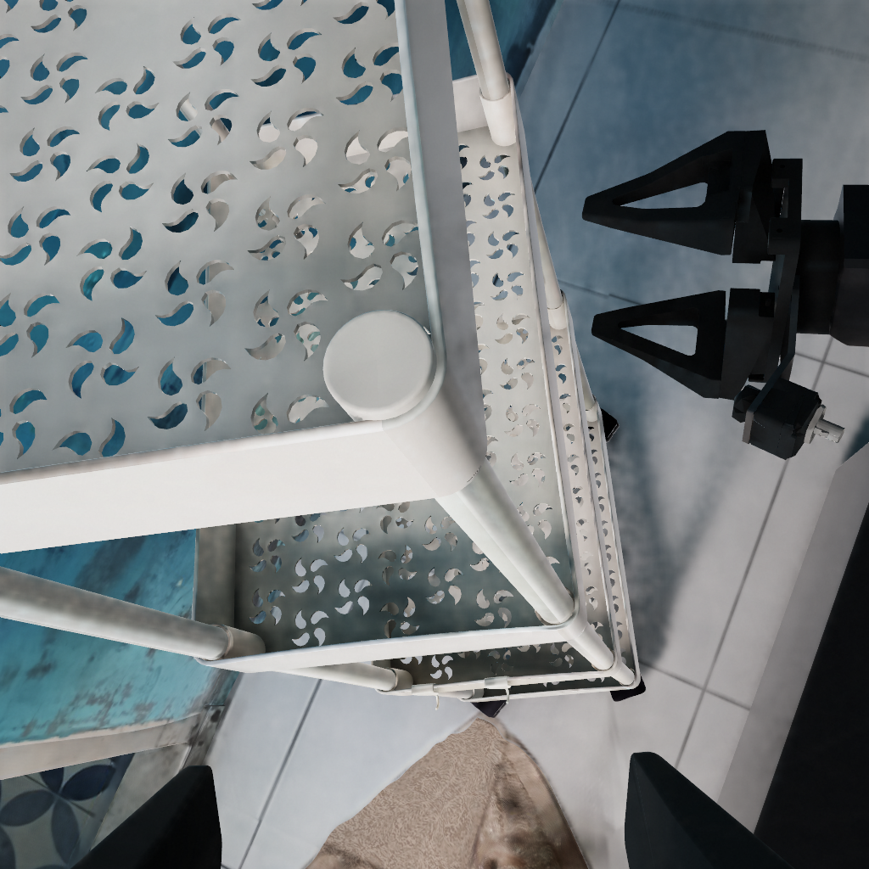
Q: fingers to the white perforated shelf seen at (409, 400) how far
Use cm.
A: ~6.0 cm
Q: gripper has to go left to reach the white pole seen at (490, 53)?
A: No
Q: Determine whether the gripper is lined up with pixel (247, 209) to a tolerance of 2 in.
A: No
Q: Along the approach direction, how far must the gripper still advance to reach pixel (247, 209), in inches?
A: ~5.7 in
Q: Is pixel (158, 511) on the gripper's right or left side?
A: Left
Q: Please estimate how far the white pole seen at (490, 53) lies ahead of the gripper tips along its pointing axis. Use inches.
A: ~16.2 in
